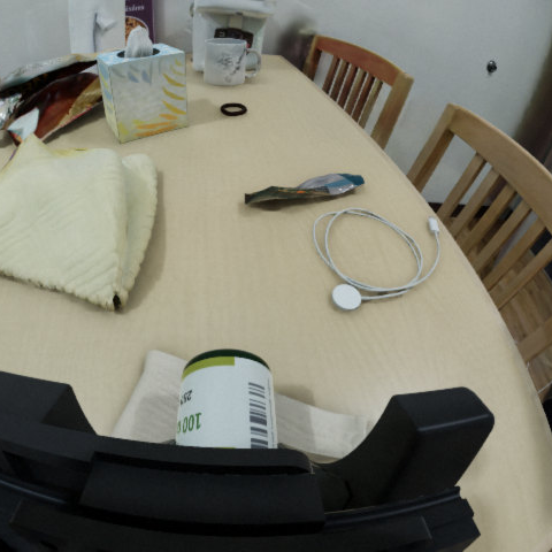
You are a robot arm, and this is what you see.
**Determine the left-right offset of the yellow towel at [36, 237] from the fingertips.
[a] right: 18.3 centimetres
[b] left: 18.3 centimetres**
[b] left: 18.3 centimetres

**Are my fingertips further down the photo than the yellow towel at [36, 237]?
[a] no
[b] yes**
[b] yes

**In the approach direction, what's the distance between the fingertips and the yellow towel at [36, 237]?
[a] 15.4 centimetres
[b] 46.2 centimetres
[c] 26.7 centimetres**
[a] 15.4 centimetres

